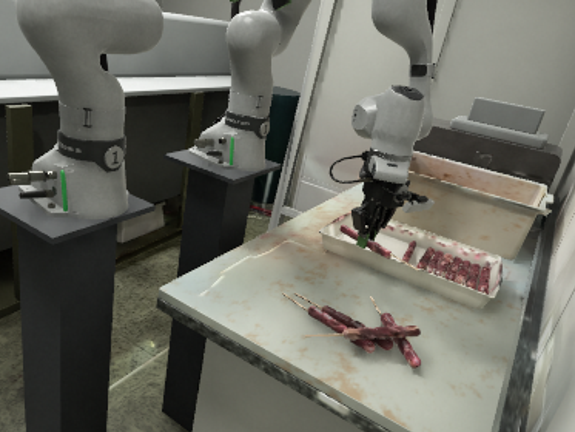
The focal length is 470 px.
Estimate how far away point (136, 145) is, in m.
2.455
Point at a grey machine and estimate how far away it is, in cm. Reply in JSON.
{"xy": [535, 159], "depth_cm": 151.9}
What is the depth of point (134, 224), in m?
2.735
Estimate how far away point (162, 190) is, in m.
2.760
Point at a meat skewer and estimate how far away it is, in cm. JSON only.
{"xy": [406, 351], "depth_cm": 84.3}
